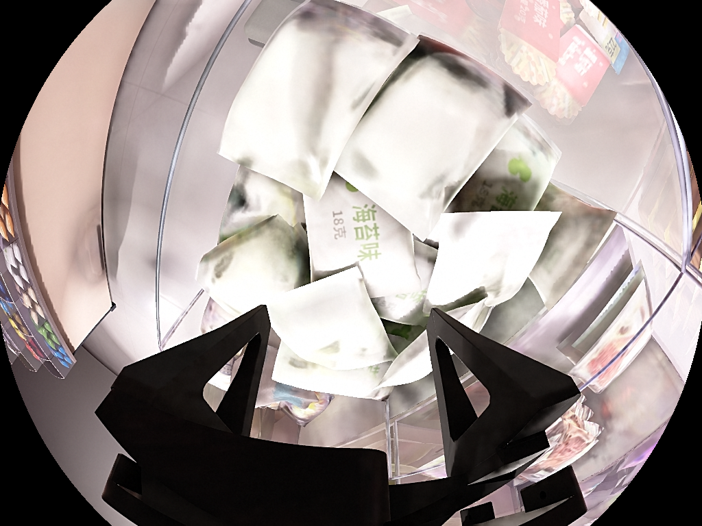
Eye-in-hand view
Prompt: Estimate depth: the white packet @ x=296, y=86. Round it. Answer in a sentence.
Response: Along the camera's viewing axis, the white packet @ x=296, y=86 is 10 cm out.

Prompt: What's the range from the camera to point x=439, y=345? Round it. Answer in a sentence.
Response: Looking through the camera, point x=439, y=345 is about 10 cm away.

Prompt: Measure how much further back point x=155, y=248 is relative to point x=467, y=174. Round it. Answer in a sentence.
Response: Along the optical axis, point x=155, y=248 lies beyond point x=467, y=174 by 98 cm.

